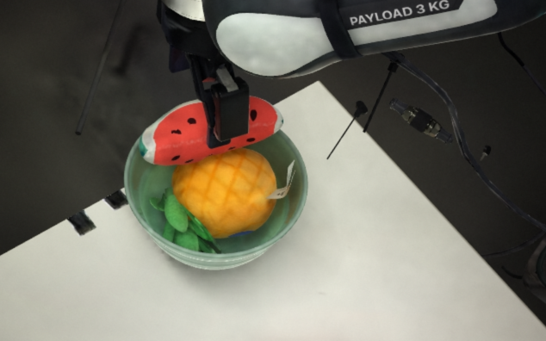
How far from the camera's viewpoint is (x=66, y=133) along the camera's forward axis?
2.545 m

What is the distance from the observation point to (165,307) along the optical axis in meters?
1.499

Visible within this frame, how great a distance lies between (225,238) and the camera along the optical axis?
1534mm

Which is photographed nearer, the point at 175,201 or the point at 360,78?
the point at 175,201

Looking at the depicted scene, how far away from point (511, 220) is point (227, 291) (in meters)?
1.091

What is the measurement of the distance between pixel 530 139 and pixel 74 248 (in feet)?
4.102

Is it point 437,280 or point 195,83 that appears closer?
point 195,83

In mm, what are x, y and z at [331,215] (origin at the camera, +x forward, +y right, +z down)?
(1573, 57, 44)

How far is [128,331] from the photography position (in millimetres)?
1481

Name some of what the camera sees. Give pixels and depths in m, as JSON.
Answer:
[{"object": "orange toy fruit", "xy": [244, 189], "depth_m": 1.479}]

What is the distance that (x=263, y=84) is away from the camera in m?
2.633

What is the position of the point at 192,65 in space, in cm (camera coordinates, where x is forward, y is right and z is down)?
(137.9, -6.8, -8.9)

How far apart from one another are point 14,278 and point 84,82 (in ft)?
3.709

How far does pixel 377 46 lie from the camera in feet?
3.719

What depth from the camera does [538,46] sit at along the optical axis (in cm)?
273.0

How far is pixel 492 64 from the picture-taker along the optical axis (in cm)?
269.9

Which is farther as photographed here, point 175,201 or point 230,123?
point 175,201

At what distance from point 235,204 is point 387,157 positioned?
0.685ft
